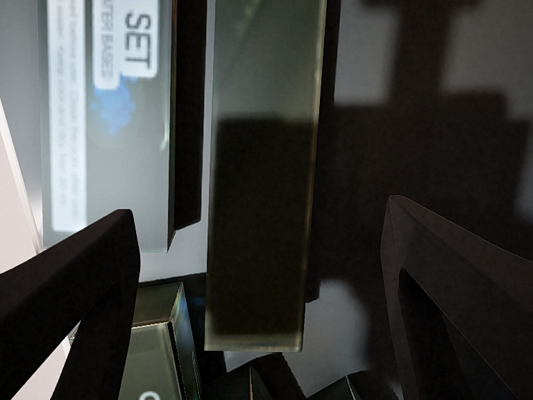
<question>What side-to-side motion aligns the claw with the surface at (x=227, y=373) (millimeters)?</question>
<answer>15 mm left</answer>
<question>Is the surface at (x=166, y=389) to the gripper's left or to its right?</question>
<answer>left</answer>
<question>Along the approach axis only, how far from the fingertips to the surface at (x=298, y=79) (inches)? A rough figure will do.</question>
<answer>3 in</answer>
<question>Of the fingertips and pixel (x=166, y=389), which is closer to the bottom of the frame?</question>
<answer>pixel (x=166, y=389)</answer>
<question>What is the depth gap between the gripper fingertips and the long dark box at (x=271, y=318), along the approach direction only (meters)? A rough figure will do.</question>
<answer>0.04 m</answer>
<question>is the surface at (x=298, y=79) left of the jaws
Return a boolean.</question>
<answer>false</answer>
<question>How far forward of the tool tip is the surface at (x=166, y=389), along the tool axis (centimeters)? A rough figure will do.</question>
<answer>3 cm</answer>
